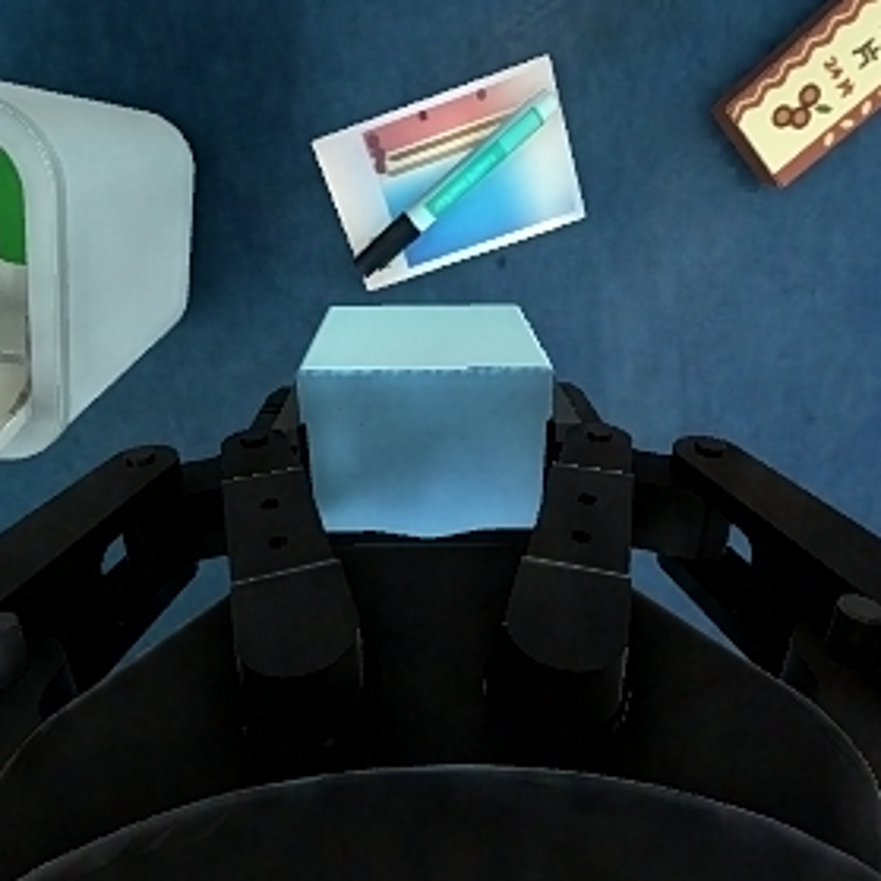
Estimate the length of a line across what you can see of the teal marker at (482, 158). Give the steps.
True size ≈ 10.1 cm
Endpoints: (413, 220), (552, 97)
Size in the image = √((552 - 413)² + (220 - 97)²) = 186 px
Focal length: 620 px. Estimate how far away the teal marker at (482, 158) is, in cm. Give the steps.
Depth = focal length · true size / size in the image = 620 · 10.1 / 186 = 33.7 cm
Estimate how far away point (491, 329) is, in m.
0.14
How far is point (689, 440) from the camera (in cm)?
11.3
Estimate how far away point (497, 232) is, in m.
0.38
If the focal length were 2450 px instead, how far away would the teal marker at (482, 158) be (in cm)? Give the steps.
Depth = focal length · true size / size in the image = 2450 · 10.1 / 186 = 133.0 cm
